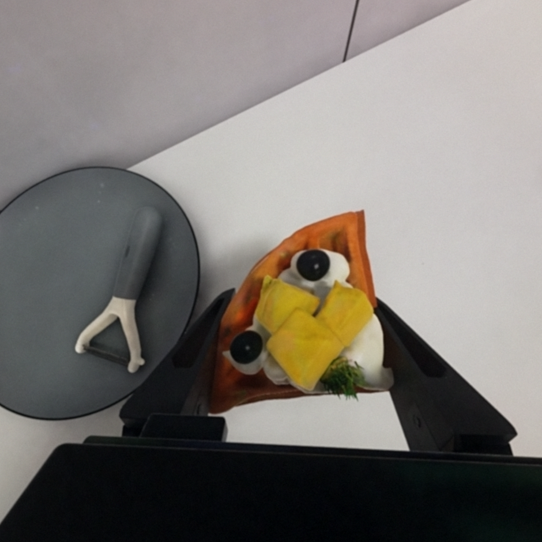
Can you tell me which is farther away, the spot at pixel (83,221) or the spot at pixel (242,44)? Answer: The spot at pixel (83,221)
Need depth of the spot at pixel (323,179) from the camera. A rough figure will do. Answer: About 23 cm
Verify: the spot at pixel (9,117) has smaller depth from the camera than the waffle at (290,305). Answer: Nope
Ranking the spot at pixel (461,145) and the spot at pixel (44,58) by distance from the camera, which comes out farther? Answer: The spot at pixel (461,145)
depth of the spot at pixel (149,138)
A rough figure will do. Answer: About 23 cm
